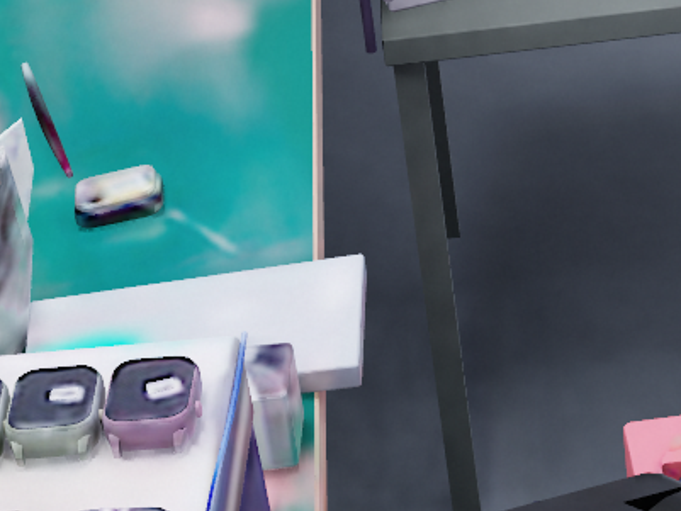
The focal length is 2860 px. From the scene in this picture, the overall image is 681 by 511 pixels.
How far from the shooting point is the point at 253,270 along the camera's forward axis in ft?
4.891

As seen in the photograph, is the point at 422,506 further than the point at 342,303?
Yes

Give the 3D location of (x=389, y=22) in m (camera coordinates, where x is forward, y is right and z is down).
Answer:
(2.249, 0.039, -0.183)

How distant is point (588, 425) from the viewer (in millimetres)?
2602

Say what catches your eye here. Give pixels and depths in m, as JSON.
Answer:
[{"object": "smartwatch", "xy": [63, 418], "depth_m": 1.144}]

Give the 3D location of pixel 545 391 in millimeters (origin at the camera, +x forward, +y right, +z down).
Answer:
(2653, 190, 126)

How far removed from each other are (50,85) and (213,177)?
0.536 ft

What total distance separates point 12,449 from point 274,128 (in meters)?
0.526

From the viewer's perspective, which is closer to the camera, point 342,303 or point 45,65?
point 342,303

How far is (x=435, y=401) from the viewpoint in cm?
266.2

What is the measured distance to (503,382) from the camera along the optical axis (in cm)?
267.3

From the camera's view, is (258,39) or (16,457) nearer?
(16,457)

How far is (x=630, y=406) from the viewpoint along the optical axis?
261.8 cm

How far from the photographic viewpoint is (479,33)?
222.5 cm

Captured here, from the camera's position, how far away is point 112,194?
157.2 centimetres

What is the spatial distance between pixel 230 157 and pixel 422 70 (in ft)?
2.129

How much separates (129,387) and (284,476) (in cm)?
22.3

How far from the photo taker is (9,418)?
1.149 meters
